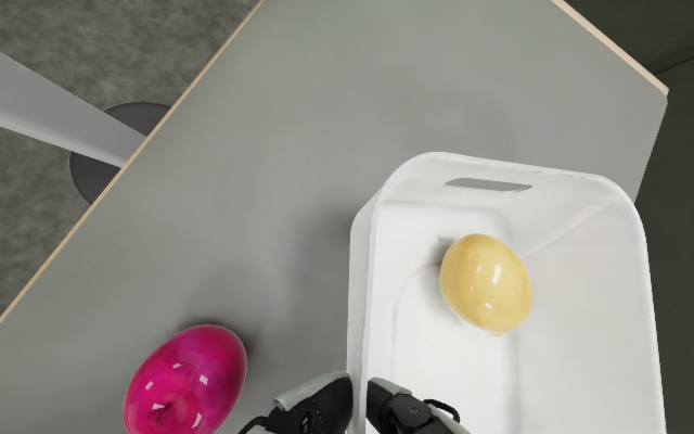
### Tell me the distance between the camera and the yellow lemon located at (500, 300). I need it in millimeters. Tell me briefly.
Its depth is about 146 mm.

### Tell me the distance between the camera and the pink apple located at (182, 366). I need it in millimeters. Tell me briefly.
Its depth is about 143 mm.

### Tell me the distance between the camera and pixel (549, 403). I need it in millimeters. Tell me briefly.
Its depth is about 184 mm.

